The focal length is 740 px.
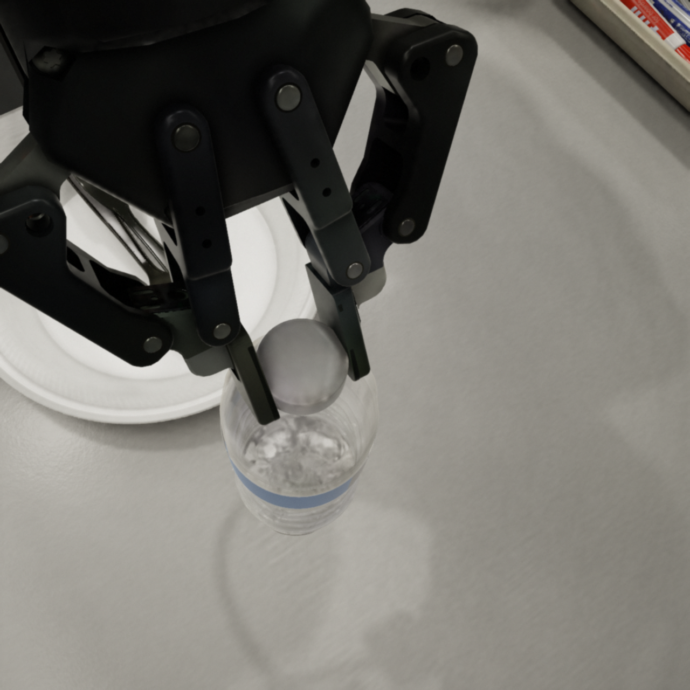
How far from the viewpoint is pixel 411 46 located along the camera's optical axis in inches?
7.16

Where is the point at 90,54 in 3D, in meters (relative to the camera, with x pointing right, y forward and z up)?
(-0.052, 0.151, 0.059)

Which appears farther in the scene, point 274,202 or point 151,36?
point 274,202

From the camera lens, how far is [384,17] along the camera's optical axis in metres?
0.188

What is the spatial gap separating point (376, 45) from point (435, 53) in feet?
0.049

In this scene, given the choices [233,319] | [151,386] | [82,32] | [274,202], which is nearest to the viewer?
[82,32]

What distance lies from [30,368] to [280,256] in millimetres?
165

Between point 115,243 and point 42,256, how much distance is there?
0.326 meters

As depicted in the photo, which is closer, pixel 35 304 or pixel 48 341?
pixel 35 304

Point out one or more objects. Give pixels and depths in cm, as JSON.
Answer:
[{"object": "tray", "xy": [642, 48], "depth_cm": 53.1}]

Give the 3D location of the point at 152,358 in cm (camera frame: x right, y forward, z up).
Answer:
(-5.1, 19.7, -0.4)

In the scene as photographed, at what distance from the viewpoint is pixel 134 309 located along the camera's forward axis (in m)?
0.190

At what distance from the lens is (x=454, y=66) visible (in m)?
0.189

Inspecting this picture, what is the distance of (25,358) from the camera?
16.72 inches

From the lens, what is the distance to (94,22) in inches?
5.21

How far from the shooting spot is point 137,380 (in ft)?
1.456

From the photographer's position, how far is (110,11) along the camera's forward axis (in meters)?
0.131

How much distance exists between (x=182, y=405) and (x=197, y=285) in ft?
0.765
